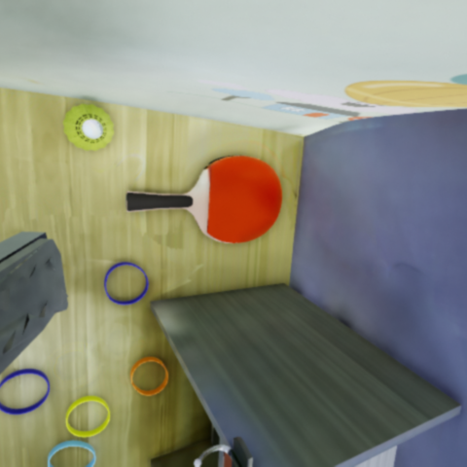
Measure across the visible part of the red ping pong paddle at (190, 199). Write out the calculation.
Actual size ≈ 26.3 cm
Endpoints: (125, 199), (281, 199)
Size in pixels = 281 − 125 = 156 px
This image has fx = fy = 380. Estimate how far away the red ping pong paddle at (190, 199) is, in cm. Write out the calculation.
Depth = focal length × actual size ÷ size in pixels = 380 × 26.3 ÷ 156 = 64.1 cm
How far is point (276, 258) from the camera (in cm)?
73.3
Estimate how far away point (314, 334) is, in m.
0.560
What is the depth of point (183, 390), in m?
0.695
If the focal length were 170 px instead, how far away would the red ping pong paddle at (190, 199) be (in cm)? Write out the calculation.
Depth = focal length × actual size ÷ size in pixels = 170 × 26.3 ÷ 156 = 28.7 cm
